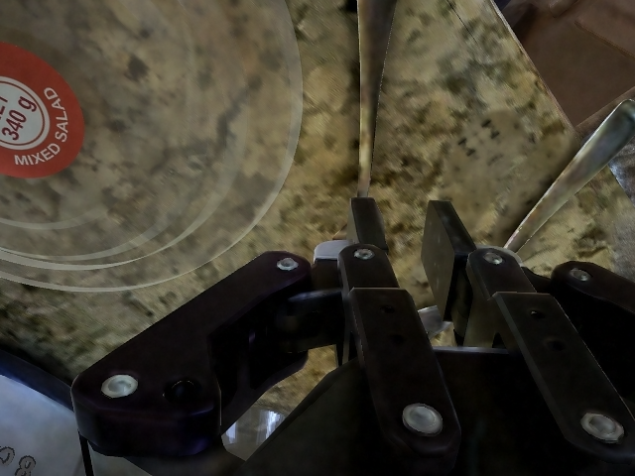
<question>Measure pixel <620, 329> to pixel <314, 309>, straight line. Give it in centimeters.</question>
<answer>6.9 centimeters.</answer>
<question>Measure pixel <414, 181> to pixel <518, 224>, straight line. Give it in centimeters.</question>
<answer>6.4 centimeters.</answer>
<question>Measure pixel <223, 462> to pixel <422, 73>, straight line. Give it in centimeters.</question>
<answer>19.4 centimeters.</answer>
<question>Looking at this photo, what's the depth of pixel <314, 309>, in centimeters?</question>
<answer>12.3 centimeters.</answer>
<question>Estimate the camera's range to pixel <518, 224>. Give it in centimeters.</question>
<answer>28.3 centimeters.</answer>
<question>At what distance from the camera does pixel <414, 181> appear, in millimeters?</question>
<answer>265 millimeters.</answer>
